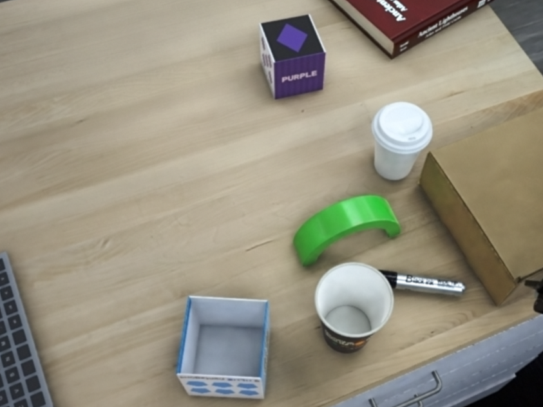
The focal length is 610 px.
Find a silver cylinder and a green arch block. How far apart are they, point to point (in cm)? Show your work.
Silver cylinder: pixel (428, 284), depth ≈ 80.0 cm
Green arch block: pixel (308, 236), depth ≈ 79.9 cm
Difference across the image ≈ 16.9 cm
Depth difference = 80.0 − 79.9 = 0.1 cm
Total distance = √(difference across the image² + depth difference²) = √(16.9² + 0.1²) = 16.9 cm
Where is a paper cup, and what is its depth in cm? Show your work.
Pixel: (350, 300)
Edges: (322, 331), (381, 273)
Apparent size = √((381 − 322)² + (331 − 273)²) = 83 px
Physical size ≈ 10.0 cm
Distance = focal length × physical size ÷ apparent size = 610 × 10.0 ÷ 83 = 73.5 cm
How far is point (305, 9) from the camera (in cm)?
105.0
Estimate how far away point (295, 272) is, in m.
0.819
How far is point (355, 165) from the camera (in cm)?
90.5
